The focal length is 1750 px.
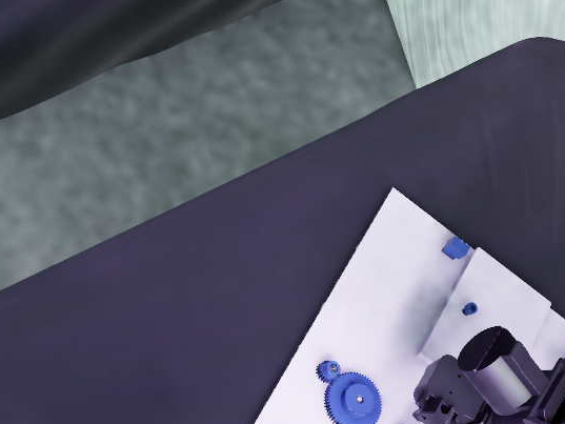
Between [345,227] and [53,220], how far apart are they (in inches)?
31.80

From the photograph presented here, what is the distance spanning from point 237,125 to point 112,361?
42.79 inches

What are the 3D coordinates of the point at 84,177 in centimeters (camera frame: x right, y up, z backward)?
(-29.4, 5.2, -261.4)

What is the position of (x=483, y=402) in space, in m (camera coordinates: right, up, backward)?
(0.192, -0.182, -1.672)

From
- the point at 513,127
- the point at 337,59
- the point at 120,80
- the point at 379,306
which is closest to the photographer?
the point at 379,306

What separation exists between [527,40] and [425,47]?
2.670 ft

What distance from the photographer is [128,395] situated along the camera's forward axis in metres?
1.704

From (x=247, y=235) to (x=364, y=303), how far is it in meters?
0.144

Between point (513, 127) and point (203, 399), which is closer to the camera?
point (203, 399)

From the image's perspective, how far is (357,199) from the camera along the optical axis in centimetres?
188.8

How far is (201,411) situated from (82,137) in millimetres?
981

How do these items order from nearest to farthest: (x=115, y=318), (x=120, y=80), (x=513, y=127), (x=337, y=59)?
(x=115, y=318), (x=513, y=127), (x=120, y=80), (x=337, y=59)

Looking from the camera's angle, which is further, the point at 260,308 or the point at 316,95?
the point at 316,95

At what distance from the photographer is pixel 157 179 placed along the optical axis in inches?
104.87

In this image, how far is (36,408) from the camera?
166.1 cm

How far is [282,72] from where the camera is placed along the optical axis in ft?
9.261

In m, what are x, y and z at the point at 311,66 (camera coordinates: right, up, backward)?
(0.048, 0.236, -2.850)

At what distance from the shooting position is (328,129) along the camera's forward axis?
2823 millimetres

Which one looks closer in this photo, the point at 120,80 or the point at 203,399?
the point at 203,399

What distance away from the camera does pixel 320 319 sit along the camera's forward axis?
1.812m

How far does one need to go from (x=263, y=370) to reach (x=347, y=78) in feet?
3.836

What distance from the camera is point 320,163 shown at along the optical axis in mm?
1883

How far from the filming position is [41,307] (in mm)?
1696
